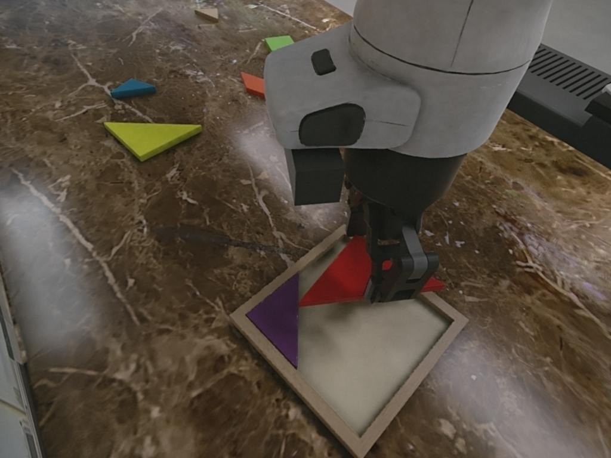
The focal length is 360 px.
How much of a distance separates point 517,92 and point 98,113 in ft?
2.708

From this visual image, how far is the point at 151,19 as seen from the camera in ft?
2.336

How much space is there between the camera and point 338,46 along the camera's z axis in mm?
188

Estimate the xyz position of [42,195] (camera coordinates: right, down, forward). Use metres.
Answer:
(-0.306, -0.038, 0.423)

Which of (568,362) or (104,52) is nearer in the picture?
(568,362)

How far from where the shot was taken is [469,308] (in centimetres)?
36.2

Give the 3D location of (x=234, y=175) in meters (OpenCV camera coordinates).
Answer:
(-0.090, -0.067, 0.459)

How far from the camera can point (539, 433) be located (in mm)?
295

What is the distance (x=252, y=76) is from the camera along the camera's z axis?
0.587 m

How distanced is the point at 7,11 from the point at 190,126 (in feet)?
1.777

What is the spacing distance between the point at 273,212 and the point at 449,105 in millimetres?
284

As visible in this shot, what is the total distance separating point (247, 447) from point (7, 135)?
50.3 cm

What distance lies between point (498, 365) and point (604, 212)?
275 mm

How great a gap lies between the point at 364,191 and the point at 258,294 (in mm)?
166

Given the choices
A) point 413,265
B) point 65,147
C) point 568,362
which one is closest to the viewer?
point 413,265

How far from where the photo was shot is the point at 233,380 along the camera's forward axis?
1.011 feet

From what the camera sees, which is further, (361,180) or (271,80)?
(361,180)

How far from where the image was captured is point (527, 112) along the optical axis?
2.629 ft

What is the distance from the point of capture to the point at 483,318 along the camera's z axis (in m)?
0.356

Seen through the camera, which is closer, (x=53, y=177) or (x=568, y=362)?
(x=568, y=362)

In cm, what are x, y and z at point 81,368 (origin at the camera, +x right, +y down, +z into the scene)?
(-19.0, 11.8, 30.8)

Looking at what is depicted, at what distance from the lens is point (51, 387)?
11.72 inches

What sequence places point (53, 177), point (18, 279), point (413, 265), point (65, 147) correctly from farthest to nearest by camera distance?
point (65, 147) > point (53, 177) > point (18, 279) > point (413, 265)
